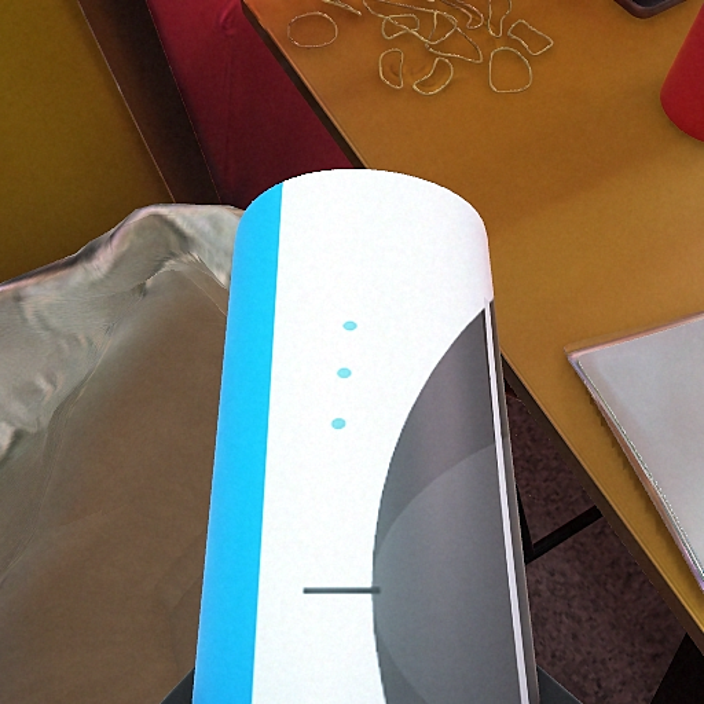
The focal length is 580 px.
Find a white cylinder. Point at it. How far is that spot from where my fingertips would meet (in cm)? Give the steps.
Where the fingertips would meet: at (357, 684), depth ≈ 9.7 cm
White cylinder: at (340, 299), depth ≈ 8.2 cm
Forward = object depth - fingertip depth = 8.2 - 9.7 = -1.5 cm
Right of the fingertips ≈ -0.3 cm
Down from the fingertips ≈ -6.3 cm
Total distance = sqrt(forward^2 + right^2 + down^2) = sqrt((-1.5)^2 + (-0.3)^2 + (-6.3)^2) = 6.5 cm
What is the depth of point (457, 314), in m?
0.086
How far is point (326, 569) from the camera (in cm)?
6.8
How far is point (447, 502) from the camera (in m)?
0.073
